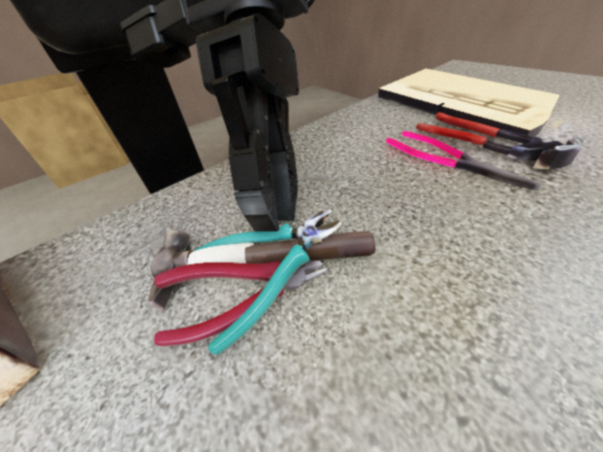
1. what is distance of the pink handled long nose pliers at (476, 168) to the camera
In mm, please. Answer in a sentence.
The depth is 364 mm.
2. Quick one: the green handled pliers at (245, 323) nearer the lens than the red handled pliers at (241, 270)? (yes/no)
Yes.
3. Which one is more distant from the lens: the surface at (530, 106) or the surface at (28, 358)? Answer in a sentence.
It would be the surface at (530, 106).
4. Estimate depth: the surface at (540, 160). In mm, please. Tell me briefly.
348 mm.
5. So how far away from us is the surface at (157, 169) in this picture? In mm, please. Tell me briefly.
Maybe 616 mm.
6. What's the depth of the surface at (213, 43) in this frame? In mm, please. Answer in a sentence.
It's about 195 mm away.
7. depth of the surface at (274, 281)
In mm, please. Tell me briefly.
Roughly 226 mm from the viewpoint.
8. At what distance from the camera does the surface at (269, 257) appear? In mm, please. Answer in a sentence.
It's roughly 259 mm from the lens.
